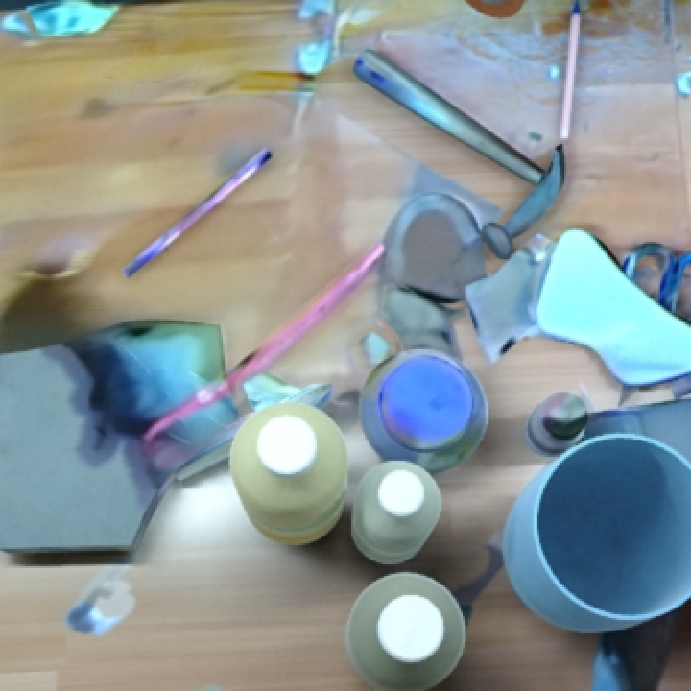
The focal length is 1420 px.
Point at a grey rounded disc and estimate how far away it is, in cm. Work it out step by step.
Position in the image: (440, 237)
Endpoints: (436, 191), (436, 302)
Apparent size = 302 - 191 = 111 px
Physical size ≈ 10.1 cm
Depth = focal length * physical size / apparent size = 1420 * 10.1 / 111 = 129.2 cm
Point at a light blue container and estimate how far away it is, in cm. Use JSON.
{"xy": [584, 521], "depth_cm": 118.6}
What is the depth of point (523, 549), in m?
1.02
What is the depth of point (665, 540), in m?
1.12
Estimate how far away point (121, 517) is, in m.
1.14
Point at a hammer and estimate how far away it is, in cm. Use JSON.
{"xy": [400, 79], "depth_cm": 125.5}
